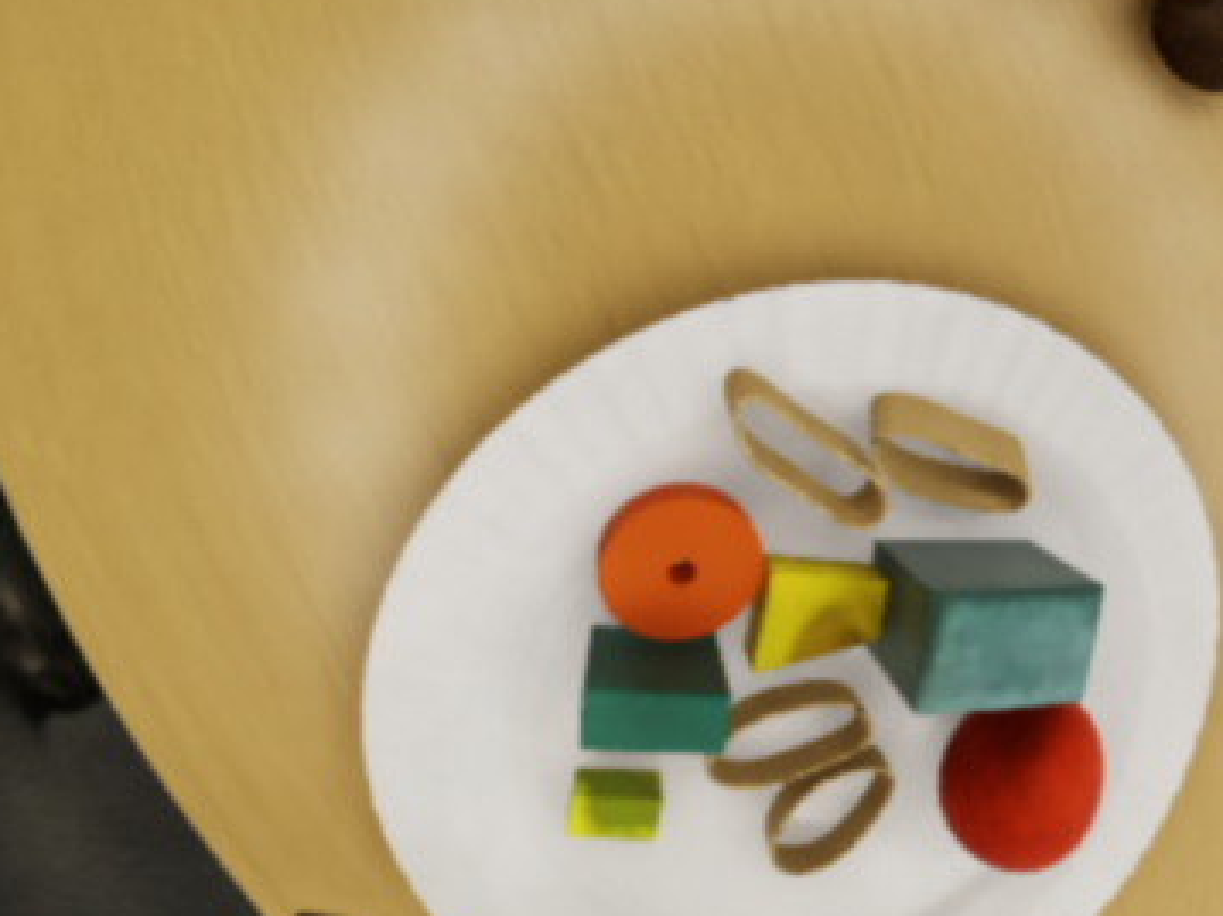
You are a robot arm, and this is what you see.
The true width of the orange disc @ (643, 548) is 1.4 inches.
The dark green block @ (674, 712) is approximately 1.1 inches in width.
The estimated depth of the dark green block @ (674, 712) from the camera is 5.6 inches.
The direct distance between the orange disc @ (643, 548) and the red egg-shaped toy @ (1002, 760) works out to 3.6 inches.
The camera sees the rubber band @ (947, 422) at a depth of 6.1 inches.
